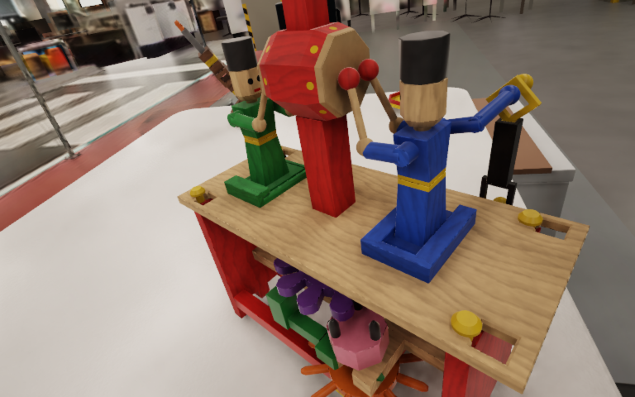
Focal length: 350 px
The depth at the spot at pixel x=315, y=385 is 8 inches.
The deck seen at x=329, y=230 and the link seen at x=505, y=158 sit about 3 inches from each other.
Looking through the camera, the blue drummer seen at x=416, y=155 is about 5 inches away.
The estimated distance from the spot at pixel x=595, y=341 to the axle seen at x=219, y=67 is 48 inches.
From the camera's viewpoint, the farther of the deck seen at x=329, y=230 and the axle seen at x=219, y=67 is the axle.
The range from the camera to the link seen at x=505, y=158 is 6 inches.
In camera coordinates, the spot at pixel x=302, y=179 has a depth of 8 inches.
